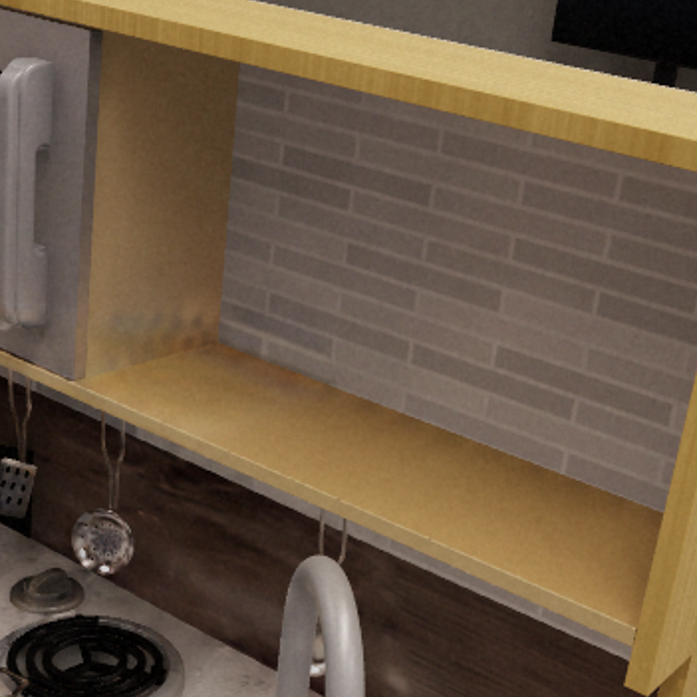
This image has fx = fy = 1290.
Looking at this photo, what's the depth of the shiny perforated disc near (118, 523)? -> Around 92 cm.
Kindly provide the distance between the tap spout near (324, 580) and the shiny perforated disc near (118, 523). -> Around 33 cm.
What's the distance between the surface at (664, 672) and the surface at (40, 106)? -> Around 43 cm.
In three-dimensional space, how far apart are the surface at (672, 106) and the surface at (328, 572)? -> Around 28 cm.
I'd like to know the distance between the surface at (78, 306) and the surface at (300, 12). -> Around 22 cm.
